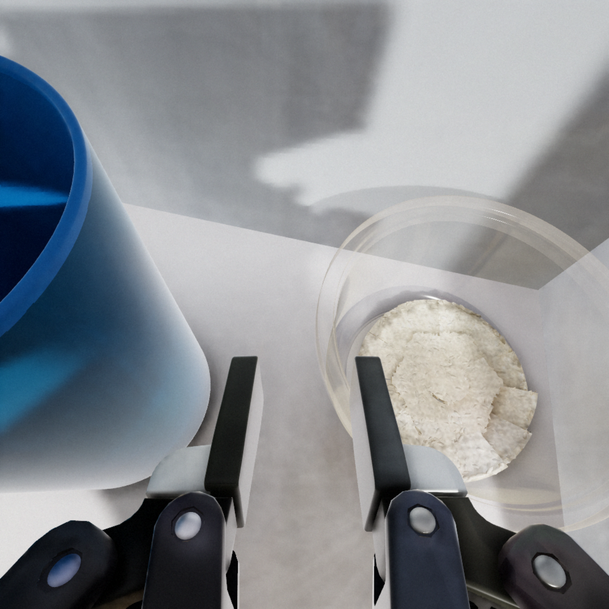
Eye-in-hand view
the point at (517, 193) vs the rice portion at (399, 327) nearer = the point at (517, 193)
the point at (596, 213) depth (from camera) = 18.1 centimetres
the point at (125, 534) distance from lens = 6.7 centimetres
